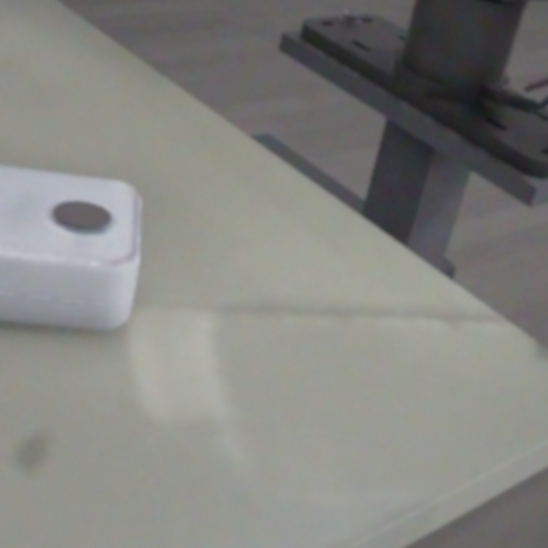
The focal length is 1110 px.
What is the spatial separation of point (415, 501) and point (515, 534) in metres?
1.162

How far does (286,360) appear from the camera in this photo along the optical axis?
15.85 inches

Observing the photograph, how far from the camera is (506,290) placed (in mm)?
1991

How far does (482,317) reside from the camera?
0.454m

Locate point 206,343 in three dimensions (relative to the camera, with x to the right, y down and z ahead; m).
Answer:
(-0.024, 0.025, 0.402)

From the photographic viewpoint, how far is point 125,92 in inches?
22.60

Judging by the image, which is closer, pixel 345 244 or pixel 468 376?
pixel 468 376

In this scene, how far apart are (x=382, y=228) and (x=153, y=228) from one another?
0.255m

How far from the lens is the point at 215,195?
49.9cm

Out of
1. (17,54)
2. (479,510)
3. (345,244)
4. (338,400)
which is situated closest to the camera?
(338,400)

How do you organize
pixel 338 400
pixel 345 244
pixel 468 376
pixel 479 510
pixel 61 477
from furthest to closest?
pixel 479 510
pixel 345 244
pixel 468 376
pixel 338 400
pixel 61 477

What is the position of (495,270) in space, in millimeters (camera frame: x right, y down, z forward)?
(411, -7, 2047)

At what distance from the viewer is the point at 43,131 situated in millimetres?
519

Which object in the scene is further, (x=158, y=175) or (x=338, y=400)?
(x=158, y=175)

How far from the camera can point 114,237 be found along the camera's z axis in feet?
1.297

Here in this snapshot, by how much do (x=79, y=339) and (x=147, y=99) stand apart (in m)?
0.214

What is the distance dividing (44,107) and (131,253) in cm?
18.0

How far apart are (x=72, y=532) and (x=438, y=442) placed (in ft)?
0.431

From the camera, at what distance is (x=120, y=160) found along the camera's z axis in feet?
1.671

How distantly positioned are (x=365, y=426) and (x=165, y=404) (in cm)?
6.8

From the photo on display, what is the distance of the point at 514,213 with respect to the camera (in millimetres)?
2267

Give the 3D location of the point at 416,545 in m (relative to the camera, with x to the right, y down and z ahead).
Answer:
(0.181, 0.343, 1.397)

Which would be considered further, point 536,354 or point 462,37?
point 462,37
